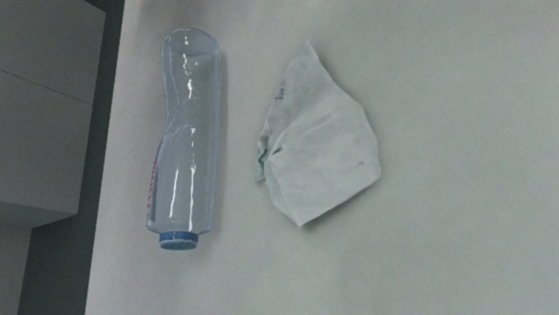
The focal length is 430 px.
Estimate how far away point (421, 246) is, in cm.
28.4
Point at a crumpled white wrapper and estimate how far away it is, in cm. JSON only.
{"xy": [308, 167], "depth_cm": 31.4}
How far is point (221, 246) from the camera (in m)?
0.394
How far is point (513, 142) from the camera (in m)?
0.266
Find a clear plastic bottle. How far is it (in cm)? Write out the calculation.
Pixel: (193, 74)
Edges: (165, 129), (219, 134)
Size in the image = sqrt((219 - 165)^2 + (134 - 129)^2) = 54 px
Physical size: about 5.0 cm
Depth = focal length * physical size / size in the image = 430 * 5.0 / 54 = 39.8 cm
